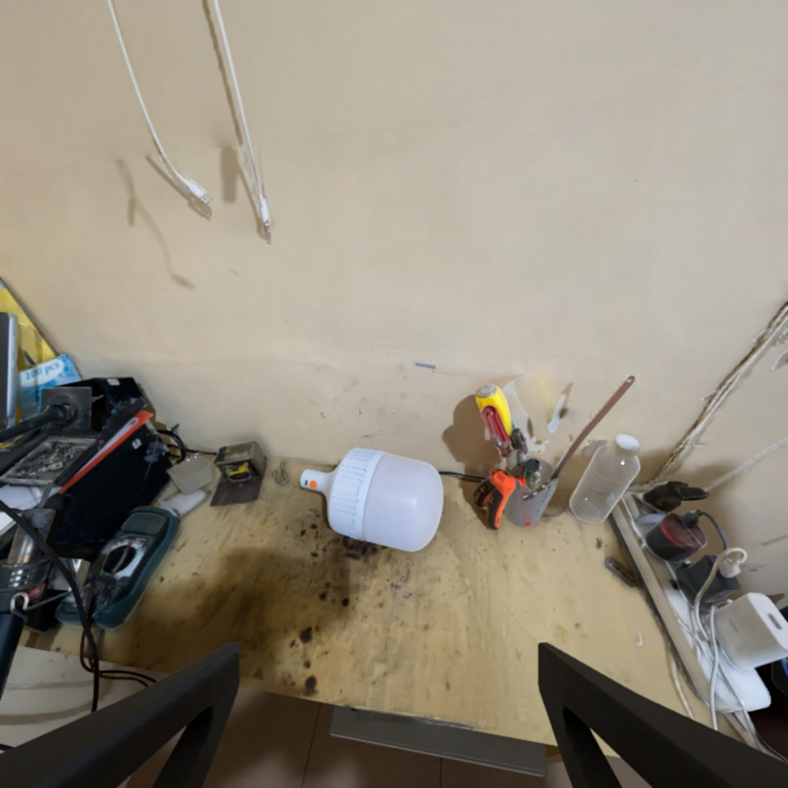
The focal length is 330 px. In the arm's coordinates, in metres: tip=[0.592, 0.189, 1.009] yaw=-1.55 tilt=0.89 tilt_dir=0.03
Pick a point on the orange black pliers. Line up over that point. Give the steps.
Orange black pliers: at (494, 504)
Spot straight below the gripper: (394, 781)
Gap right in the picture ≈ 0.145 m
Gap up in the picture ≈ 0.245 m
Picture right, in the arm's axes = (cos(yaw), sin(yaw)) = (cos(-1.55), sin(-1.55)) = (0.021, -1.000)
Picture up, in the arm's axes = (-sin(yaw), cos(yaw)) = (1.000, 0.021)
Move = gap right × picture right + gap up × picture up = 0.145 × (0.021, -1.000) + 0.245 × (1.000, 0.021) = (0.248, -0.140) m
Goal = tip + move = (0.592, 0.189) + (0.248, -0.140) = (0.840, 0.049) m
Length of the move = √(0.248² + (-0.140)²) = 0.285 m
Lined up already (within 0.02 m)? 0.285 ≥ 0.02, so no
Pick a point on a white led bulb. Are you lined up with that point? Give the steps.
White led bulb: at (384, 491)
Spot straight below the gripper: (394, 781)
Gap right in the picture ≈ -0.012 m
Gap up in the picture ≈ 0.227 m
Picture right, in the arm's axes = (cos(yaw), sin(yaw)) = (cos(-1.55), sin(-1.55)) = (0.021, -1.000)
Picture up, in the arm's axes = (-sin(yaw), cos(yaw)) = (1.000, 0.021)
Move = gap right × picture right + gap up × picture up = -0.012 × (0.021, -1.000) + 0.227 × (1.000, 0.021) = (0.227, 0.017) m
Goal = tip + move = (0.592, 0.189) + (0.227, 0.017) = (0.819, 0.206) m
Length of the move = √(0.227² + 0.017²) = 0.228 m
Lined up (within 0.02 m)? 0.228 ≥ 0.02, so no
